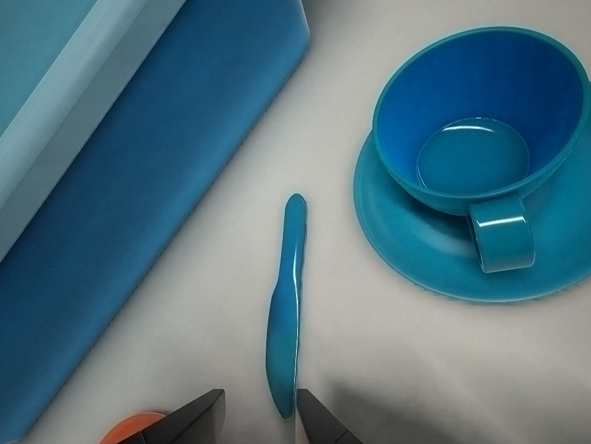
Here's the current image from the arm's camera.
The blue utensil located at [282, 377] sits 15.0 centimetres from the camera.
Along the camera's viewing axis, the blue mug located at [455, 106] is 13.5 centimetres out.
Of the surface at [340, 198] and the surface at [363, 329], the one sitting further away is the surface at [340, 198].
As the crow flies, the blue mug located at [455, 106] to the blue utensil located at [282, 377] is 13.7 centimetres.
